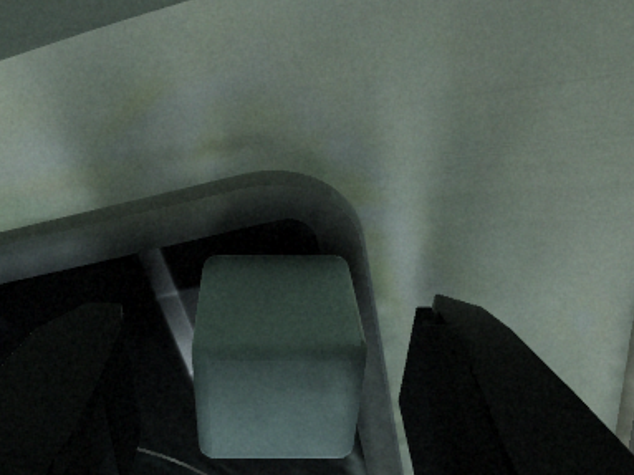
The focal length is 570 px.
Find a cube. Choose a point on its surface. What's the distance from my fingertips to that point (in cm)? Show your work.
Where the fingertips would meet: pixel (272, 346), depth ≈ 9.7 cm
Cube: pixel (302, 371), depth ≈ 8.0 cm
Forward = object depth − fingertip depth = 8.0 − 9.7 = -1.7 cm
Right of the fingertips ≈ 0.4 cm
Down from the fingertips ≈ 0.1 cm
Total distance = √(forward² + right² + down²) = √((-1.7)² + 0.4² + 0.1²) = 1.7 cm
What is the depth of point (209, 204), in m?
0.093
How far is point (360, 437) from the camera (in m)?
0.125
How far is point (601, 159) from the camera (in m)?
0.093
